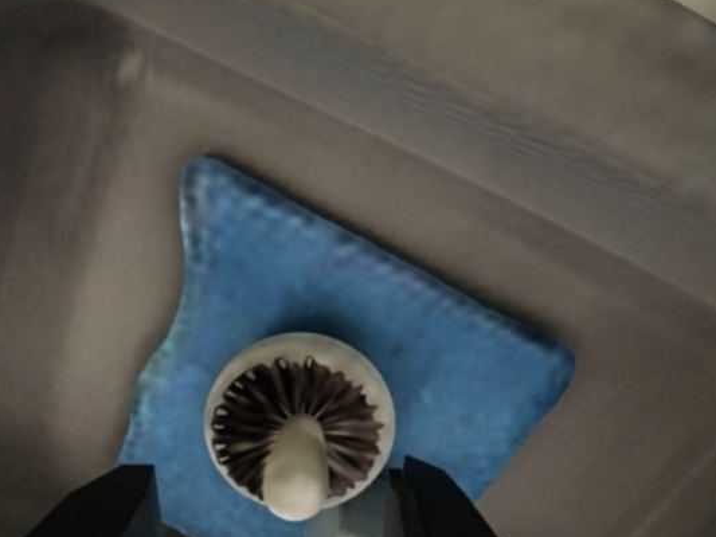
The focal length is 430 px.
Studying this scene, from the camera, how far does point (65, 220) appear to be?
4.16 inches

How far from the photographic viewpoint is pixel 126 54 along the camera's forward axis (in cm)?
9.4

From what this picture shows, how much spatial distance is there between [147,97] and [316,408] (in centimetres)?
8.4

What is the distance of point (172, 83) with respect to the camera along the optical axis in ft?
0.32

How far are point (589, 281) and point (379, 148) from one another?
68mm

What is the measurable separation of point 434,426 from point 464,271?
4.5 centimetres

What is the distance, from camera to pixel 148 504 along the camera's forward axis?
6.7 cm

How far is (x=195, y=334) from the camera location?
11.2cm

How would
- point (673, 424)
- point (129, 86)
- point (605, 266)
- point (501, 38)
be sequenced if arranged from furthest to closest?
point (673, 424) > point (605, 266) > point (129, 86) > point (501, 38)

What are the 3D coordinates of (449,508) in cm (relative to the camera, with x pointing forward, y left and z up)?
(6.5, -1.3, -3.5)

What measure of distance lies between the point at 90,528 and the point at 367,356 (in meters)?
0.07

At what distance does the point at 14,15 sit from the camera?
0.08 meters

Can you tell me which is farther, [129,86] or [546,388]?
[546,388]

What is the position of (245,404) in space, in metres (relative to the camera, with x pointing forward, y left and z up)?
(0.098, 0.026, -0.031)

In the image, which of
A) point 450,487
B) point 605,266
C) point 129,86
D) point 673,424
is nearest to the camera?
point 450,487

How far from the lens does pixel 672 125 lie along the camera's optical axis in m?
0.04

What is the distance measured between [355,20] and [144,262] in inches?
3.73

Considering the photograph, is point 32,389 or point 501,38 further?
point 32,389

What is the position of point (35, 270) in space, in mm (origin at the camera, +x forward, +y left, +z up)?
(109, 87, -1)

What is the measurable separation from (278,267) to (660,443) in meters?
0.13

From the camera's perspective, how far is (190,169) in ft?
0.33

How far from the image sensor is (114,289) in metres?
0.11

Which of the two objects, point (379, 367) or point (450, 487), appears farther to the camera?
point (379, 367)
